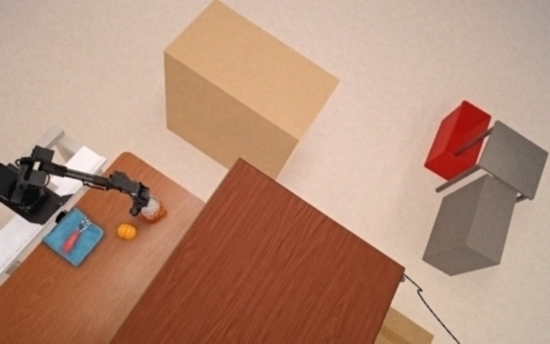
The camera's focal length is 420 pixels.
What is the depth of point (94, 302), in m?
1.386
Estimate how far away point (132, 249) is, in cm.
147.2
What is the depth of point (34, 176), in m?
1.127
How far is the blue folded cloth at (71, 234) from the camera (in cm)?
144.0
